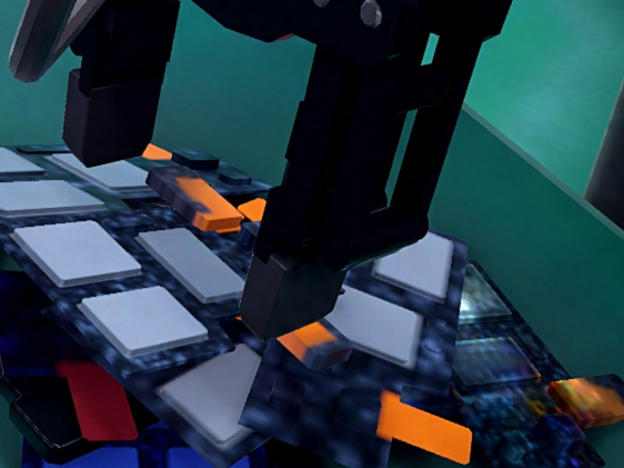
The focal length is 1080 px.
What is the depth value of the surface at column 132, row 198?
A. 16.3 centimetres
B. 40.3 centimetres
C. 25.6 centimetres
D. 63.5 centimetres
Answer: C.
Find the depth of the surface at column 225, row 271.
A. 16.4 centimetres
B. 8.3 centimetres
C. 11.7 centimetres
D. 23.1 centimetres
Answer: D.
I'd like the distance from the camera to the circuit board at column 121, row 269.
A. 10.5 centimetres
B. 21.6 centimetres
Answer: B.
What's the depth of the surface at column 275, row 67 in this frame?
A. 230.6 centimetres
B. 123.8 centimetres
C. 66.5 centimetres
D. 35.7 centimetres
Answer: D.
